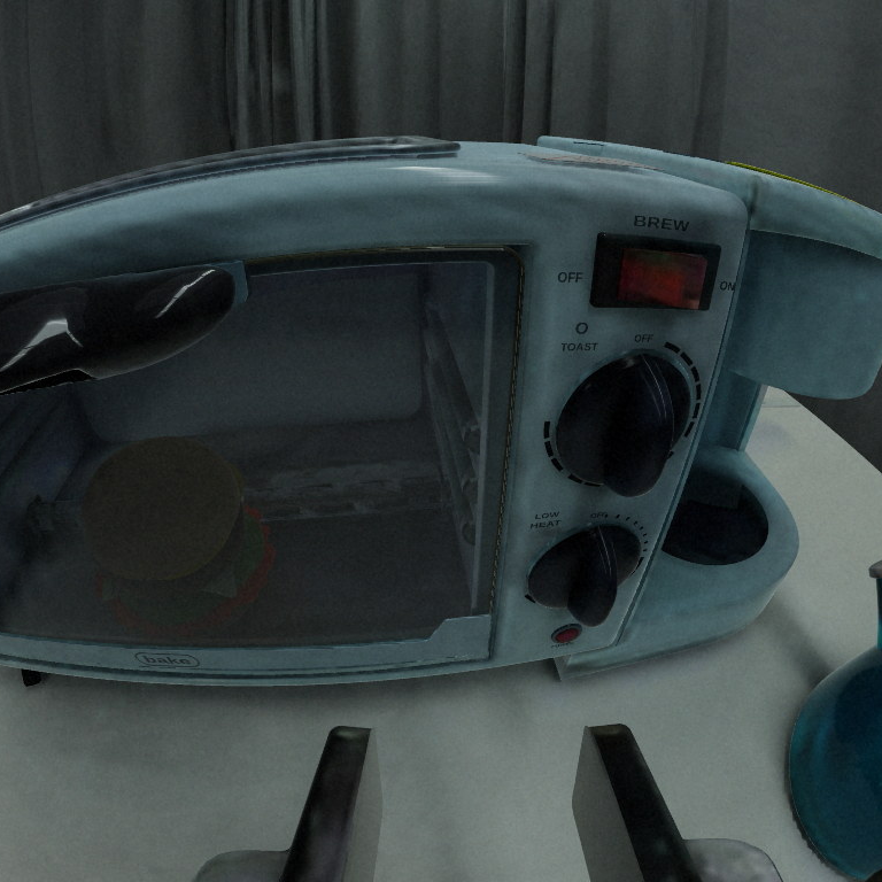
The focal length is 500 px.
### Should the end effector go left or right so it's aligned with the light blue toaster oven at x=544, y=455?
Should be right.

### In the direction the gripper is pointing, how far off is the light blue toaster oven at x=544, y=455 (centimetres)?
About 5.7 centimetres, forward only.

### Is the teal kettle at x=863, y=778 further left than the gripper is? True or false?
False

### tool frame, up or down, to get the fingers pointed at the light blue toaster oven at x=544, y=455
You'd move up.

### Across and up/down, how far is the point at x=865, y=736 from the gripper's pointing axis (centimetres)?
Go 15.4 centimetres right and 6.5 centimetres down.

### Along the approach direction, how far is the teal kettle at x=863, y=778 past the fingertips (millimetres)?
Roughly 29 millimetres.

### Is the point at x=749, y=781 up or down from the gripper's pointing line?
It's down in the gripper's frame.

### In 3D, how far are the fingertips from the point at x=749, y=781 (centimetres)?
17.5 centimetres in a straight line.

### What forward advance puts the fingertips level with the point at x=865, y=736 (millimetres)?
About 40 millimetres along the axis.

